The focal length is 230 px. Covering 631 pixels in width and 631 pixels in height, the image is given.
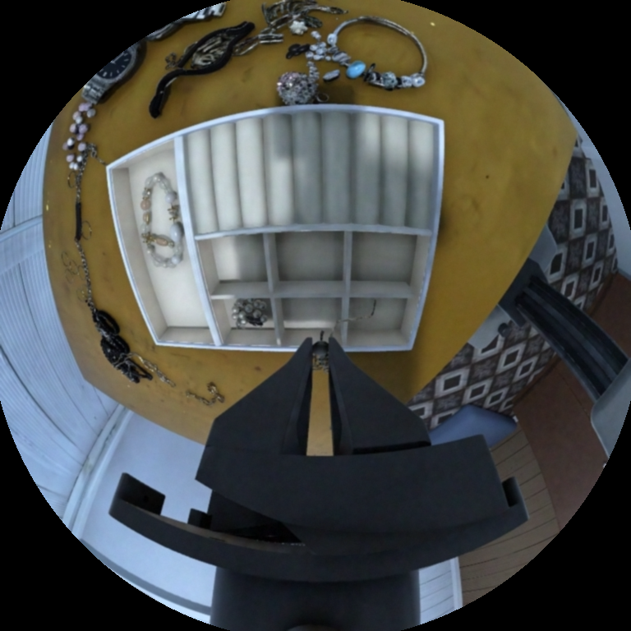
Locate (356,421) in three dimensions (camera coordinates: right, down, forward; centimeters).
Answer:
(1.0, 2.5, 4.9)

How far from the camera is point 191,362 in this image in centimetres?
20.9

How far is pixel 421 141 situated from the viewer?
0.279 ft

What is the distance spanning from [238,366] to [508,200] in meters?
0.278

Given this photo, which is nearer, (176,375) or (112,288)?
(112,288)

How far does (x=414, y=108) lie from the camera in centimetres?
8.7

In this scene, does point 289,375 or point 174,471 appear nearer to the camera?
point 289,375

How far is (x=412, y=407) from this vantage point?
1.077 metres

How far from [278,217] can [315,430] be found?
0.259 m

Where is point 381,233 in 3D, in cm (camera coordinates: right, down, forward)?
(4.2, -5.2, 13.3)

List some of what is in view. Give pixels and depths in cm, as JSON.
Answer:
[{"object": "pale bead bracelet", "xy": [175, 227], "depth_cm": 12.5}, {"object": "silver chain", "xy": [79, 228], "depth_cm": 12.3}, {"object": "black cord jewelry", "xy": [156, 116], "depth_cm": 8.3}, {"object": "silver necklace", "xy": [316, 347], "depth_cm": 11.6}, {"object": "silver bangle", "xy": [389, 85], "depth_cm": 7.5}]

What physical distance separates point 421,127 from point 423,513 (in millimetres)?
152

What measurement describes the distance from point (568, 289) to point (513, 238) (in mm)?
1291

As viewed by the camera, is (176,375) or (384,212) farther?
(176,375)

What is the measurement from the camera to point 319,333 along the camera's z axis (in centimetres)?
17.1

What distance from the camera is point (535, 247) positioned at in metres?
0.397

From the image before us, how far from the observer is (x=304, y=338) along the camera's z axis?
168 mm

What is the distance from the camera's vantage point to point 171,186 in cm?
11.5
